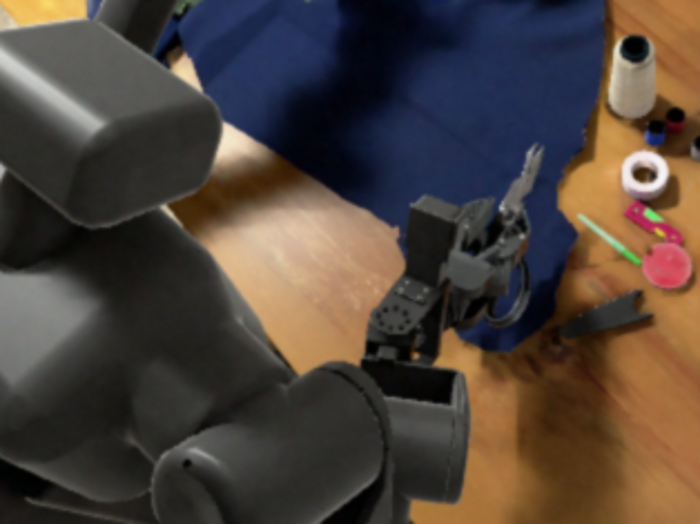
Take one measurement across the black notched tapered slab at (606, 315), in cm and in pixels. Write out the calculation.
Physical size ≈ 8.6 cm
Edges: (559, 332), (632, 307)
Size in the image = √((632 - 559)² + (332 - 307)²) = 77 px
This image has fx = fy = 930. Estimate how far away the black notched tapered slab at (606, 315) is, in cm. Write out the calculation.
Distance from the camera = focal length · physical size / size in the image = 930 · 8.6 / 77 = 103.9 cm
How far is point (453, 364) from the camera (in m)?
1.049
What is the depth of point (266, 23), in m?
1.303
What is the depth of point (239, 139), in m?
1.227
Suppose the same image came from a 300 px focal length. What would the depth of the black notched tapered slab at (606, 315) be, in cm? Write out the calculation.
Distance from the camera = focal length · physical size / size in the image = 300 · 8.6 / 77 = 33.5 cm
